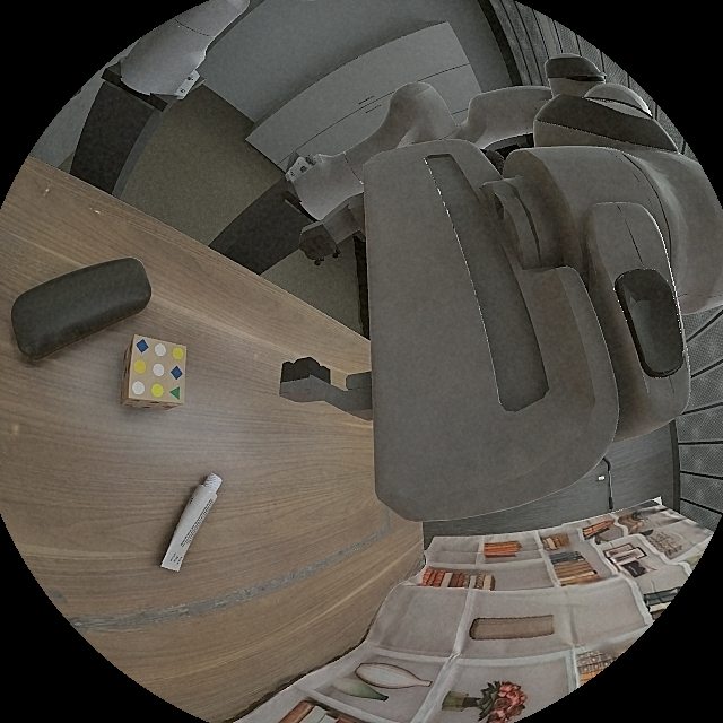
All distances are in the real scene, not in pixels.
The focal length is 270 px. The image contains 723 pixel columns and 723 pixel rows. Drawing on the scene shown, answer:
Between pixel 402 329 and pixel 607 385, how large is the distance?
6.5 cm

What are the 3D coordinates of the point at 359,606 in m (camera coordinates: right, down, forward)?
(-0.003, 0.480, 0.377)

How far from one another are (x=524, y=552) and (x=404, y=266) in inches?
36.18

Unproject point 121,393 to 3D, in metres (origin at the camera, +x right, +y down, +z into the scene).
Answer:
(-0.233, 0.031, 0.188)

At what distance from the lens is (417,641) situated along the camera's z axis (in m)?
0.308

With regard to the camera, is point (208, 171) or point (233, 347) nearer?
point (233, 347)

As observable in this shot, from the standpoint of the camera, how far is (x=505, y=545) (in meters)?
0.682

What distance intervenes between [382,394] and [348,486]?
0.443 metres

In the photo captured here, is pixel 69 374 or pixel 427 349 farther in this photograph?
pixel 69 374

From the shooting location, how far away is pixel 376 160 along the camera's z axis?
0.450 ft

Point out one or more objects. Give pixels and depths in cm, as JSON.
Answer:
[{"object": "patterned toy cube", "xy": [164, 371], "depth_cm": 19.8}, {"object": "white toothpaste tube", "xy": [196, 511], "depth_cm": 20.9}, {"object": "black glasses case", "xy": [104, 286], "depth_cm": 16.4}]

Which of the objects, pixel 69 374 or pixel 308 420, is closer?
pixel 69 374

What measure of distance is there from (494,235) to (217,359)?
0.325 m

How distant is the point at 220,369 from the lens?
1.018 ft

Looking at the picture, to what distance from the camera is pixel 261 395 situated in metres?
0.358

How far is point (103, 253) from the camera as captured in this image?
185 millimetres

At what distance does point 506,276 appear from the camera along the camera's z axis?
0.082m

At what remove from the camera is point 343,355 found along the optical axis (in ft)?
1.856
